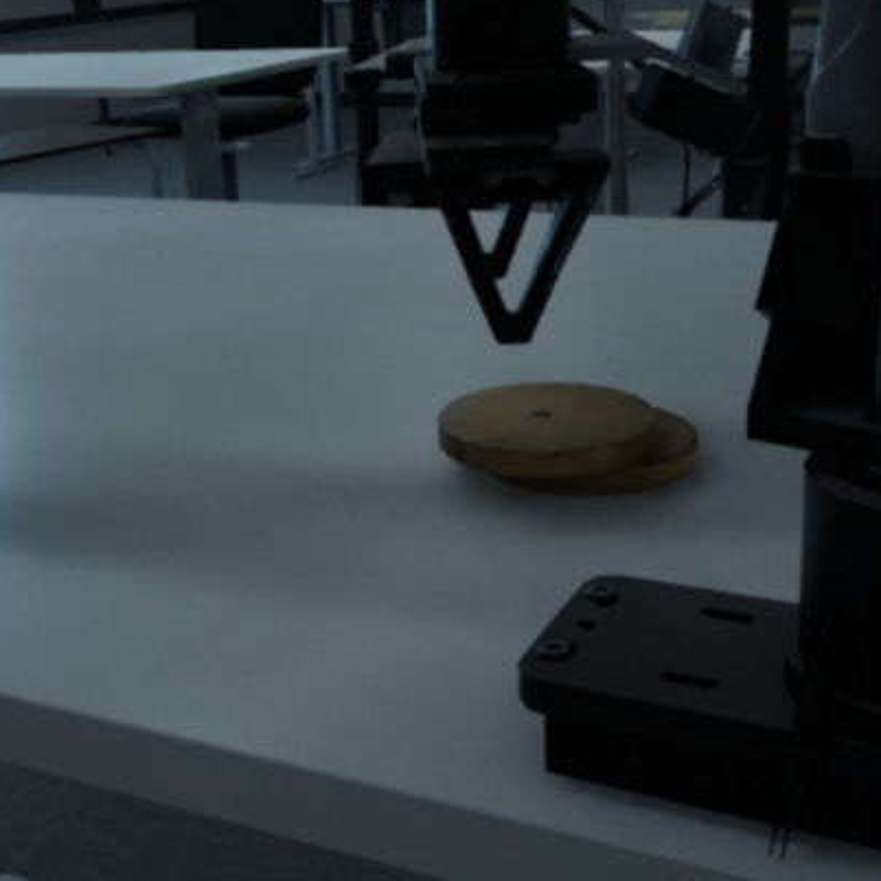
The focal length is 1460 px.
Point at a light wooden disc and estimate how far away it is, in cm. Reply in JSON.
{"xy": [520, 430], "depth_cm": 59.6}
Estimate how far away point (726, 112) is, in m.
0.564
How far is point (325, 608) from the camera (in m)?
0.499
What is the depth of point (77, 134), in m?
2.482
